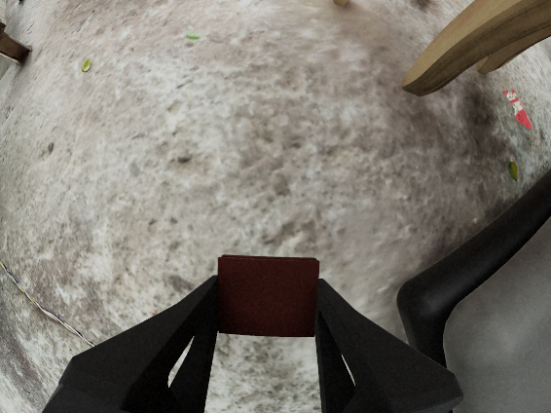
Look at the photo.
> Tell me how much farther the gripper must advance to line up with the light wooden round top stool at [459, 43]. In millimeters, please. Leave out the unit.
123
> What's the image-vertical offset of the light wooden round top stool at [459, 43] from the gripper's line in the wrist camera? In millimeters, please.
152 up
> Is the light wooden round top stool at [459, 43] found on the right side of the jaws from the camera's view?
Yes
